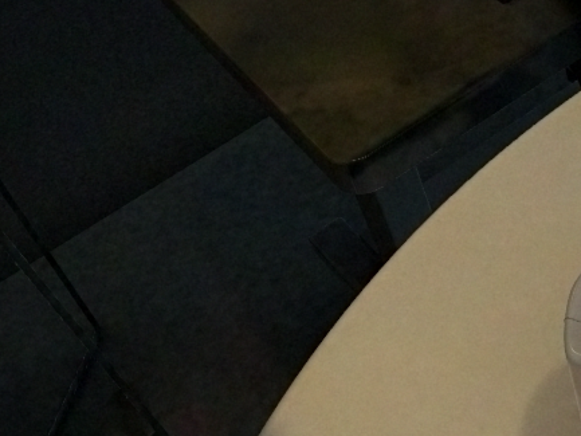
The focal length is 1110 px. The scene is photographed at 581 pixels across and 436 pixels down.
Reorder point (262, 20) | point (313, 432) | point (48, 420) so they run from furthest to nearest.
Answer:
1. point (48, 420)
2. point (262, 20)
3. point (313, 432)

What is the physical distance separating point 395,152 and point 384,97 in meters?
0.038

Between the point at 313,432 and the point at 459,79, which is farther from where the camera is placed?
the point at 459,79

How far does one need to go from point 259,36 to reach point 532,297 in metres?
0.308

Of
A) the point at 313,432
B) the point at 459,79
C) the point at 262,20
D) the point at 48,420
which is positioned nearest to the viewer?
the point at 313,432

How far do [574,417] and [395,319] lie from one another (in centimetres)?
8.8

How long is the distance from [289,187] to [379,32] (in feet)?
4.963

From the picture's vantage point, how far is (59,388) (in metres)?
2.016

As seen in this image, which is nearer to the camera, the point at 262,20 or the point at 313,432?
the point at 313,432

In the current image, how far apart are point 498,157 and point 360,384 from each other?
12.9cm

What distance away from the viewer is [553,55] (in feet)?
2.017

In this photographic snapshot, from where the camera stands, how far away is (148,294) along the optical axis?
2.102 metres

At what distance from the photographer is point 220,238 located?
2139mm

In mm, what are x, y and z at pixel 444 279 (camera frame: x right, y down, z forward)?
(65, 26, 471)

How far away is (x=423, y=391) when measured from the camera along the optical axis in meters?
0.439

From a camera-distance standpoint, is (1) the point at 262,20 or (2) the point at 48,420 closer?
(1) the point at 262,20

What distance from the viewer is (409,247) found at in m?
0.489

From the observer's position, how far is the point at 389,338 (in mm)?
460

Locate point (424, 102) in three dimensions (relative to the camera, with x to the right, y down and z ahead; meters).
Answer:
(0.073, -0.063, 0.606)

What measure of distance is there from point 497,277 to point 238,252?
164.3 centimetres

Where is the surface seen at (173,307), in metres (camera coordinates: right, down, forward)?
(-0.216, 0.166, 2.056)

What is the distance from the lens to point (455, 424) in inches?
16.70

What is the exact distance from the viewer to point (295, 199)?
2142mm
